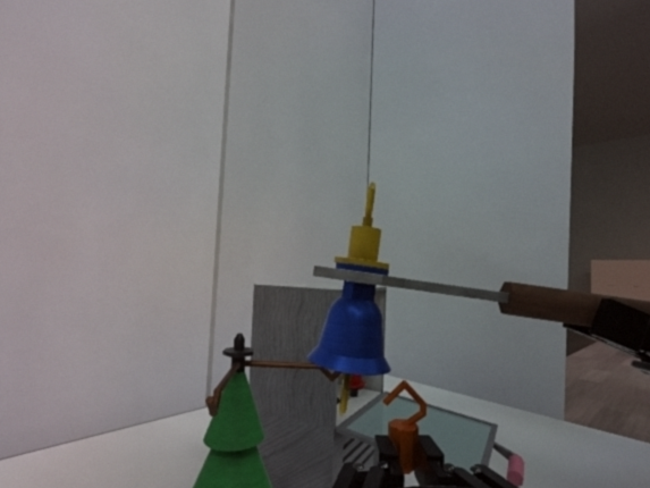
Measured from the camera, the orange cylinder at (405,428) is 167 millimetres away.
Looking through the camera, the point at (374,245) is about 185 millimetres away.
The depth of the cap at (361,254) is 183 millimetres.
The bell at (348,331) and the point at (233,481) differ in depth, and the closer of them is the bell at (348,331).
Between the point at (211,372) and the point at (273,291), the one more in the foreground is the point at (273,291).
The z-distance from the camera to the point at (20,476) is 412 millimetres.
